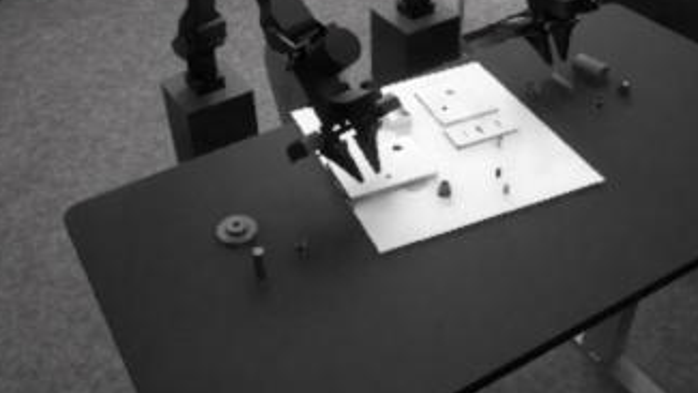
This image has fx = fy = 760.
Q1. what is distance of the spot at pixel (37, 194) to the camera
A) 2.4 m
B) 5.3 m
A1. A

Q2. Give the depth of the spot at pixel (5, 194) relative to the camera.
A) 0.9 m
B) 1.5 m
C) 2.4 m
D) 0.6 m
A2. C

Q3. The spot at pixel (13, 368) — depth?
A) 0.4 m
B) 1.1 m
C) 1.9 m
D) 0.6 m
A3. C

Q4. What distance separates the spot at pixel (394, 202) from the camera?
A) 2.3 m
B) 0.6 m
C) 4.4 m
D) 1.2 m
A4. D

